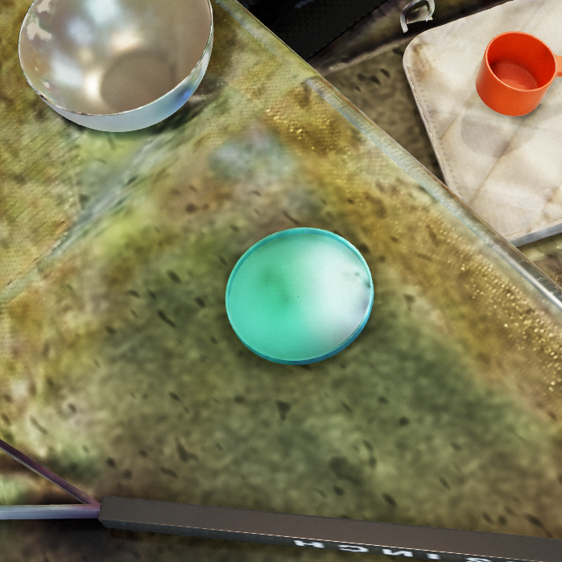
Please report the distance between the lens and point (535,437).
Answer:
About 856 mm
From the camera's point of view, is point (96,485) or the orange scoop at pixel (509,68) farther away?
Answer:
The orange scoop at pixel (509,68)
From this vantage point, how far off is the green lid at pixel (307,299)?
Answer:
About 913 mm
Estimate depth: the silver metal bowl at pixel (103,61).
Answer:
About 1012 mm
Distance of the silver metal bowl at pixel (103,61) relative to the green lid at pixel (307,299)?
Answer:
About 222 mm
From where the camera stands, is point (18,320) or point (500,24) closer?
Answer:
Point (18,320)
depth of point (93,376)
Answer:
About 915 mm
Along the viewing direction, how far away is point (407,143)?
Answer:
About 1156 mm
